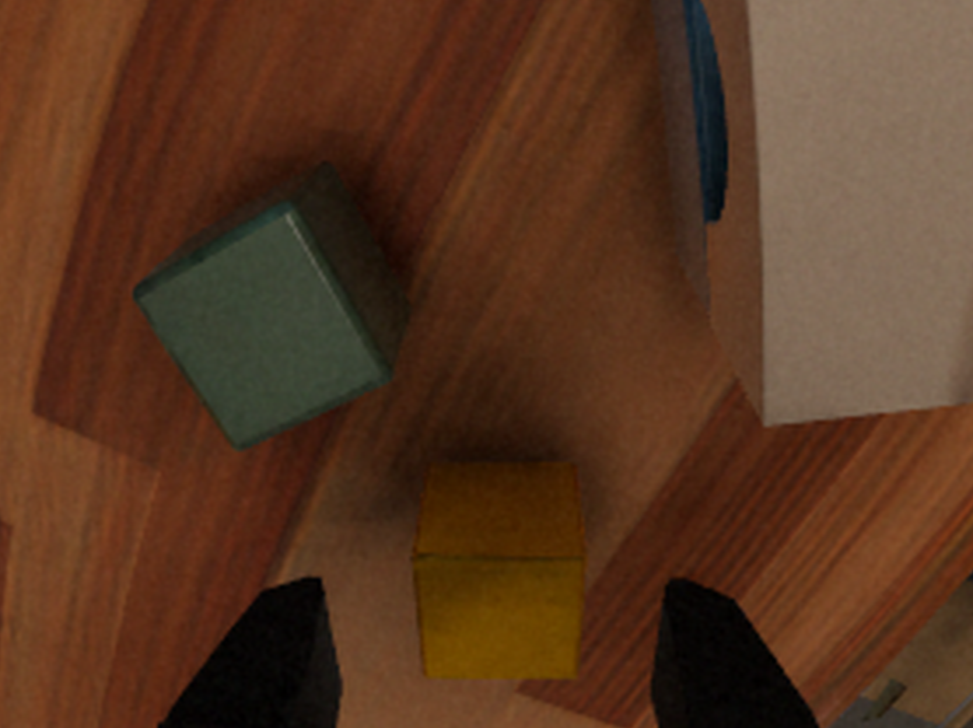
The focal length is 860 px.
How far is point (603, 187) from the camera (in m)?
0.135
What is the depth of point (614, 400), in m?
0.155
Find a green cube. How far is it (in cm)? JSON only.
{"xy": [246, 288], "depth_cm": 11.3}
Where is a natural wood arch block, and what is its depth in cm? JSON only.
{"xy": [915, 47], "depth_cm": 6.9}
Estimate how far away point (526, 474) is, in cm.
15.7
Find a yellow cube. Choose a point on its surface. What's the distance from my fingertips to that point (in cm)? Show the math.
Where the fingertips would meet: pixel (496, 629), depth ≈ 13.9 cm
Yellow cube: pixel (509, 600), depth ≈ 14.0 cm
Forward = object depth − fingertip depth = 14.0 − 13.9 = 0.1 cm
Right of the fingertips ≈ 0.2 cm
Down from the fingertips ≈ -0.5 cm
Total distance = √(forward² + right² + down²) = √(0.1² + 0.2² + (-0.5)²) = 0.5 cm
